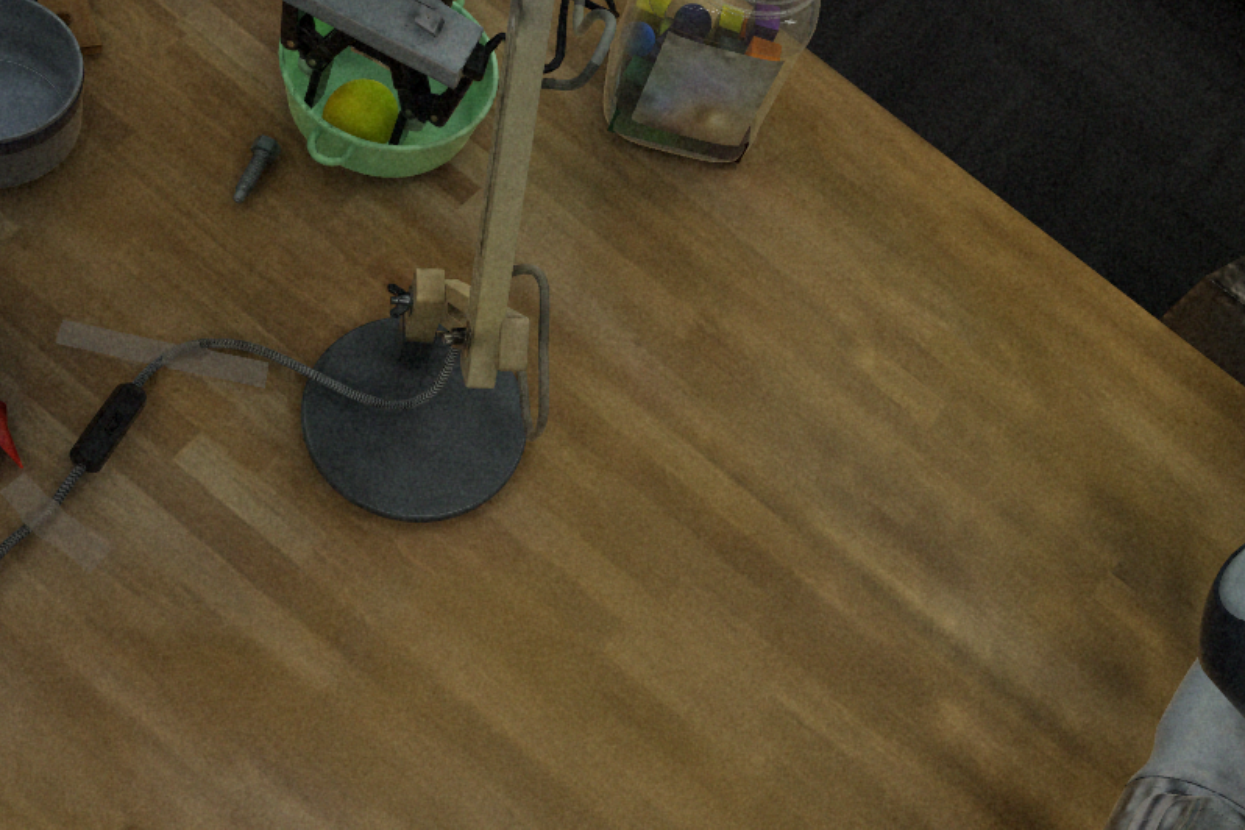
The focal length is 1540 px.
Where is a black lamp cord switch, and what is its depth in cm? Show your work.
Pixel: (133, 398)
Endpoints: (82, 464), (137, 385)
Apparent size = √((137 - 82)² + (464 - 385)²) = 96 px
Physical size ≈ 6.1 cm
Distance = focal length · physical size / apparent size = 1540 · 6.1 / 96 = 97.9 cm
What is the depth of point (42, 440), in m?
0.95
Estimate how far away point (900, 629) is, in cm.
105.7
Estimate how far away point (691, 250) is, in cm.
116.2
